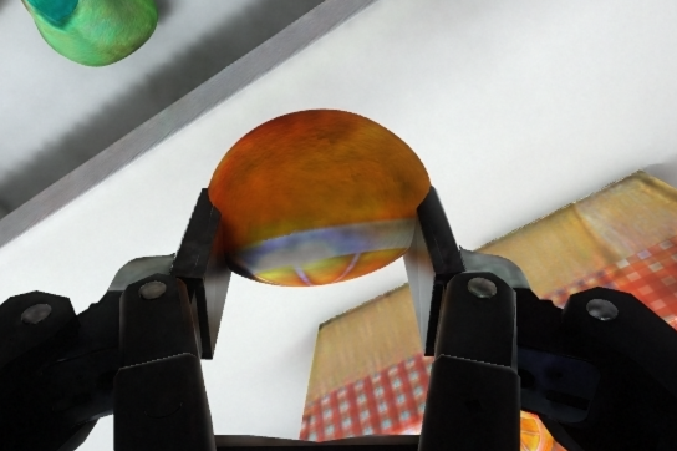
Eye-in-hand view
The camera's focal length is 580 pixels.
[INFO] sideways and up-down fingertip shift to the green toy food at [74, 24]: left by 13 cm; up by 0 cm
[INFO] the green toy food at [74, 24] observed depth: 32 cm
